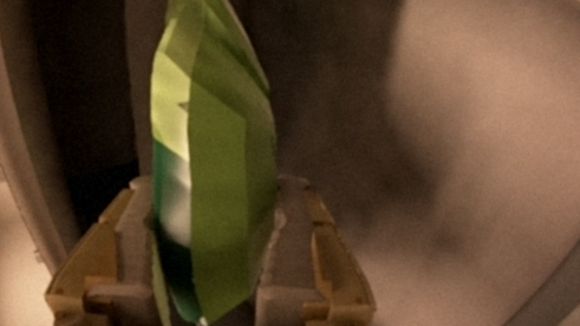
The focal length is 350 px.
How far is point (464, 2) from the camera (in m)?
0.144
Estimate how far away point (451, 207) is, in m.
0.184
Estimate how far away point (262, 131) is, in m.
0.144
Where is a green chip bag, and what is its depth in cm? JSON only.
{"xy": [202, 70], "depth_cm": 13.1}
